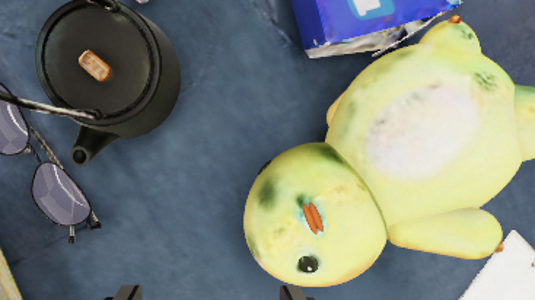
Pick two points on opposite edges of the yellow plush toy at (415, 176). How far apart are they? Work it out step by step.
Actual span ≈ 17.6 cm
Edges: (301, 285), (514, 83)
Apparent span = √((514 - 301)² + (285 - 83)²) = 294 px
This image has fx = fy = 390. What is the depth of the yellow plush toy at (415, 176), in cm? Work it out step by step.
Depth = focal length · actual span / apparent span = 390 · 17.6 / 294 = 23.3 cm
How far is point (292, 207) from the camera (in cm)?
23.9
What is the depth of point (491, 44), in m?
0.318
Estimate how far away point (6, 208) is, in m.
0.316
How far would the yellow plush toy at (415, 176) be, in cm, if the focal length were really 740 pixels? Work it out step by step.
Depth = focal length · actual span / apparent span = 740 · 17.6 / 294 = 44.3 cm
